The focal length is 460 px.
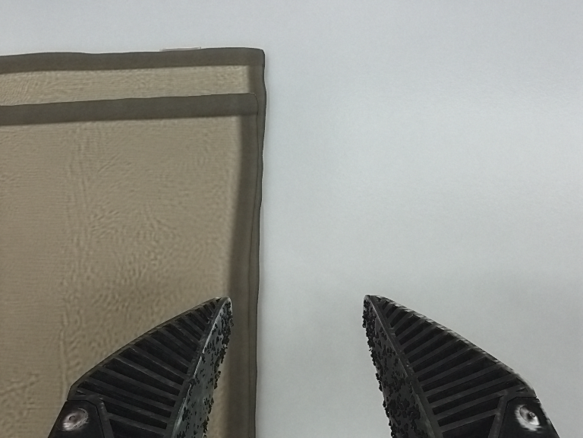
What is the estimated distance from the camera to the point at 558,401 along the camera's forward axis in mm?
198

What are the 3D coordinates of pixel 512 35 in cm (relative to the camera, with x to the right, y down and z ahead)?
(14.6, -12.2, 30.3)

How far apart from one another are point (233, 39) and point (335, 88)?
0.082 meters

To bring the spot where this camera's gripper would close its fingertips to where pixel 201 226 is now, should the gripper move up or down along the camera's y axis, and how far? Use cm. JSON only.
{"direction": "up", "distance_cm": 2.3}

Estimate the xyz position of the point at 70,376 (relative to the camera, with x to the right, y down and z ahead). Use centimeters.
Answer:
(-10.0, 7.1, 20.5)

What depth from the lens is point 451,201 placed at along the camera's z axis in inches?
9.68

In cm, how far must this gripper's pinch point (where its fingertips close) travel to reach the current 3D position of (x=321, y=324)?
7.1

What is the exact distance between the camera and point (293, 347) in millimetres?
213

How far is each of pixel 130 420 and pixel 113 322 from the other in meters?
0.131

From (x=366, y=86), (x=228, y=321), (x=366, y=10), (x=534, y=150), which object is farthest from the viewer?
(x=366, y=10)

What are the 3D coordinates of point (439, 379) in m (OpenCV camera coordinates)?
(0.035, 0.038, 0.107)

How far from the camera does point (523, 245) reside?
233 mm

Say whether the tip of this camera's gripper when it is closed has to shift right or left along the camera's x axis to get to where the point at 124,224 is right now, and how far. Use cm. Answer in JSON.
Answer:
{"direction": "left", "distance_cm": 9.0}

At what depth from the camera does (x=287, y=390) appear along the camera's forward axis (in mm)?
204

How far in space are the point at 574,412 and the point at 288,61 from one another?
0.245m

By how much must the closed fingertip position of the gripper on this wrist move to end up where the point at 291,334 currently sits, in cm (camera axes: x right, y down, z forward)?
(-0.2, 2.8, 6.4)

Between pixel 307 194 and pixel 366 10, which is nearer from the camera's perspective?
pixel 307 194

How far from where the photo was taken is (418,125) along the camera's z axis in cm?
27.1

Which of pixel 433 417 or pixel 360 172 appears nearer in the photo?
pixel 433 417

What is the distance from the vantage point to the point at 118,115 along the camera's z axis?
0.904 ft

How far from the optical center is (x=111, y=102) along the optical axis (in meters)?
0.281

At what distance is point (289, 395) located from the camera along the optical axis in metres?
0.203

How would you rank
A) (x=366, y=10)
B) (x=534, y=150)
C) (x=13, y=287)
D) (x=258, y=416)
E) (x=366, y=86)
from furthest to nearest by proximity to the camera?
1. (x=366, y=10)
2. (x=366, y=86)
3. (x=534, y=150)
4. (x=13, y=287)
5. (x=258, y=416)

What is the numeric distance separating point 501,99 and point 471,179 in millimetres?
64

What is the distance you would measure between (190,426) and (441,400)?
5.8cm

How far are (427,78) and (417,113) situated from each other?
0.098 ft

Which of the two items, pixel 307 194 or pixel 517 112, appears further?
pixel 517 112
